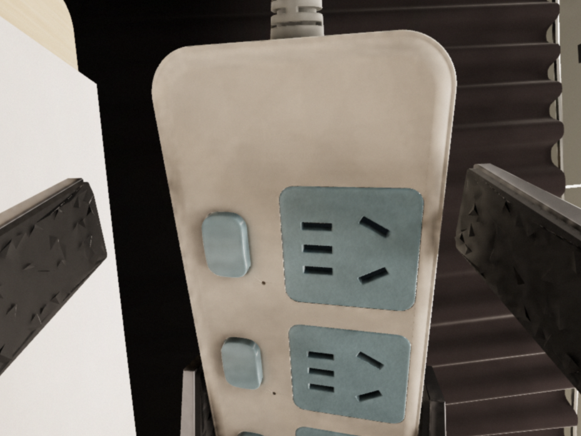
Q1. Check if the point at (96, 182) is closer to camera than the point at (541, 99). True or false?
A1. True

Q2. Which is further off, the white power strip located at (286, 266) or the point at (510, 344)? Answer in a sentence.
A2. The point at (510, 344) is further.

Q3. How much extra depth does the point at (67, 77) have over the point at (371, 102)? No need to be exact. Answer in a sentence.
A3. Depth difference is 30 cm.

